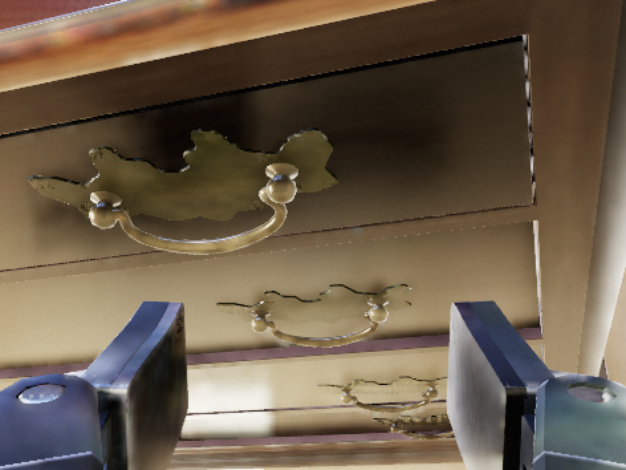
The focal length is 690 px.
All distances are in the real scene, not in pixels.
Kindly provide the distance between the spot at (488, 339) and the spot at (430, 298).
9.3 in

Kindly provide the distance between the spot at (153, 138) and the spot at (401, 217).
3.6 in

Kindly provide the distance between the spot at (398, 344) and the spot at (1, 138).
10.3 in

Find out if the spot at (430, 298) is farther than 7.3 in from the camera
yes

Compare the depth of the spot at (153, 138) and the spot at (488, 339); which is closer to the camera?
the spot at (488, 339)

